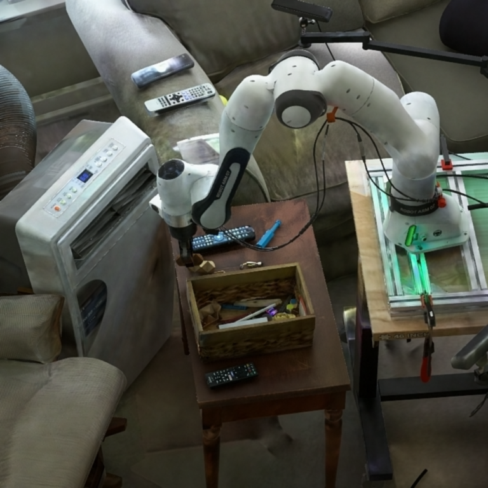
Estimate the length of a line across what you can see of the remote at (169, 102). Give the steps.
True size ≈ 21.3 cm
Edges: (145, 110), (214, 89)
Size in the image = √((214 − 145)² + (110 − 89)²) = 72 px
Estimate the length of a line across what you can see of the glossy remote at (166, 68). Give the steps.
True size ≈ 18.8 cm
Edges: (133, 82), (191, 58)
Size in the image = √((191 − 133)² + (82 − 58)²) = 63 px
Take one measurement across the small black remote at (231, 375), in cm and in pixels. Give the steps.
True size ≈ 13.0 cm
Edges: (207, 382), (256, 369)
Size in the image = √((256 − 207)² + (382 − 369)²) = 51 px
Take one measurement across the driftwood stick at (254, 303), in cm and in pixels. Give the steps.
True size ≈ 12.1 cm
Edges: (233, 304), (278, 302)
Size in the image = √((278 − 233)² + (304 − 302)²) = 45 px
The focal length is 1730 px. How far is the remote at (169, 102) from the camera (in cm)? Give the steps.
Depth = focal length × true size / size in the image = 1730 × 21.3 / 72 = 511.8 cm
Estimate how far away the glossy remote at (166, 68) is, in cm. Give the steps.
Depth = focal length × true size / size in the image = 1730 × 18.8 / 63 = 516.3 cm
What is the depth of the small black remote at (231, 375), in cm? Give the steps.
Depth = focal length × true size / size in the image = 1730 × 13.0 / 51 = 441.0 cm
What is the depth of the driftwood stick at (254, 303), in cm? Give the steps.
Depth = focal length × true size / size in the image = 1730 × 12.1 / 45 = 465.2 cm
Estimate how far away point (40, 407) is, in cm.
450.9
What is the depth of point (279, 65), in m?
4.17
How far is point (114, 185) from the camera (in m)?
4.58
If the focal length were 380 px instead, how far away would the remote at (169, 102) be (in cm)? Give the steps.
Depth = focal length × true size / size in the image = 380 × 21.3 / 72 = 112.4 cm
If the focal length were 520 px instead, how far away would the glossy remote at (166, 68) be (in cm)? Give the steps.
Depth = focal length × true size / size in the image = 520 × 18.8 / 63 = 155.2 cm
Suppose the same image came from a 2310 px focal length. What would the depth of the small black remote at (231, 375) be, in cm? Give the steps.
Depth = focal length × true size / size in the image = 2310 × 13.0 / 51 = 588.8 cm
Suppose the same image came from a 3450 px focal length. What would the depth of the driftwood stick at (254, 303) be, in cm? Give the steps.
Depth = focal length × true size / size in the image = 3450 × 12.1 / 45 = 927.7 cm
